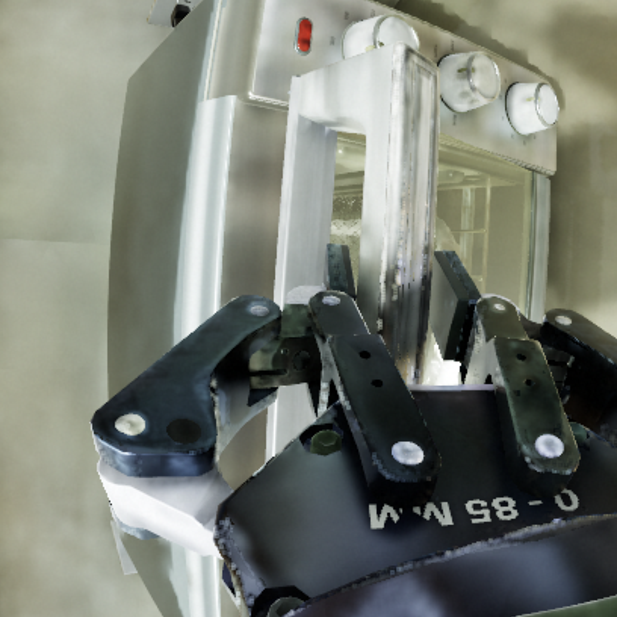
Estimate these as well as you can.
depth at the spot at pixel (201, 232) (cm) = 23
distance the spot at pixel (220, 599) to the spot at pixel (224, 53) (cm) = 29
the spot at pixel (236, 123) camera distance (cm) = 22
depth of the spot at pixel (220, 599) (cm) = 24
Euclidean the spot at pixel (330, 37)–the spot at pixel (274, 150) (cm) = 7
